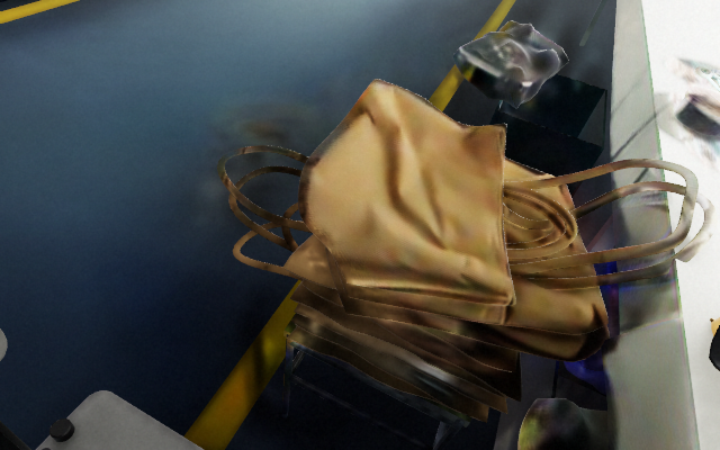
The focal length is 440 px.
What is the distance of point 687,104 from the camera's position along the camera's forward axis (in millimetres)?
895

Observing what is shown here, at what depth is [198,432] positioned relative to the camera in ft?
3.819

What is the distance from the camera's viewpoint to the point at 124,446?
0.941m

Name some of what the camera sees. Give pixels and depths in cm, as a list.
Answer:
- bag (433, 210): 71.1 cm

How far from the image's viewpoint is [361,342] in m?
0.805

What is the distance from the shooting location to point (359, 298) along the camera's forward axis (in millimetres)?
625

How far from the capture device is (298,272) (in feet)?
2.414

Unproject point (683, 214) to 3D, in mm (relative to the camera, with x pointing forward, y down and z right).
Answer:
(645, -16, 472)

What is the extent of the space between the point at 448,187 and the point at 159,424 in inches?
32.64

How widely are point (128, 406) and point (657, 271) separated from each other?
107.8 cm

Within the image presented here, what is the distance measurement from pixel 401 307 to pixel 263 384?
0.812m

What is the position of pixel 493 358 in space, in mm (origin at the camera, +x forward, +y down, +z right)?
(661, 200, 200)

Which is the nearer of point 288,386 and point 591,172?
point 591,172

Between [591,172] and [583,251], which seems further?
[591,172]

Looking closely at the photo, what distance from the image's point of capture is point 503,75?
1474 mm

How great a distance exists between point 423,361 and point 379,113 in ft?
1.518

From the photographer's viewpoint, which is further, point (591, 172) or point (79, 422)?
point (79, 422)

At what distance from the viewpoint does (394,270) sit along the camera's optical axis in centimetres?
60.8
